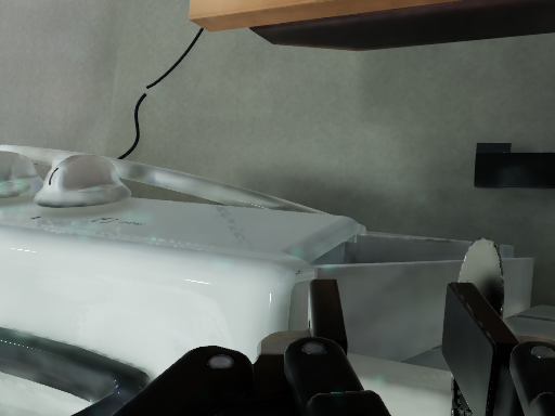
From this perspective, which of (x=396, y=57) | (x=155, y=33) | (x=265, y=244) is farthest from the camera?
(x=155, y=33)

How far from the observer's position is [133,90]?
1.491 m

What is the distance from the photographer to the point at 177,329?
246 mm

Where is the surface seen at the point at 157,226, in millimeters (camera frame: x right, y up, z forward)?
(-60, -9, 311)

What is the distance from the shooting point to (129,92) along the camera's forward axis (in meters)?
1.497

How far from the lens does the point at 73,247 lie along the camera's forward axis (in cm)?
27.4

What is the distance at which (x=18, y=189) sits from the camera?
386 mm

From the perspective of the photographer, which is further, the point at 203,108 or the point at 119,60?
the point at 119,60

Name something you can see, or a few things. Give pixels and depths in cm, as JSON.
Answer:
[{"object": "stove knob", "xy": [65, 190], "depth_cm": 34.7}]

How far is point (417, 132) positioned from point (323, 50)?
26.9 centimetres

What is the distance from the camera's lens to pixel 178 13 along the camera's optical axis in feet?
4.755

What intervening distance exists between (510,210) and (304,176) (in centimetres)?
39.9

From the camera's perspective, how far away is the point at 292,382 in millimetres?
115

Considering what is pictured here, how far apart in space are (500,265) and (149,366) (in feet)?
0.470

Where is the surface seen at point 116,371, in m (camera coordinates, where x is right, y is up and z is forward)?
(-0.065, -0.066, 0.251)

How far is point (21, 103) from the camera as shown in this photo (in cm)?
167.9

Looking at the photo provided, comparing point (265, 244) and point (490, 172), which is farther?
point (490, 172)

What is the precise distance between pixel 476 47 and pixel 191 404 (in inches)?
44.16
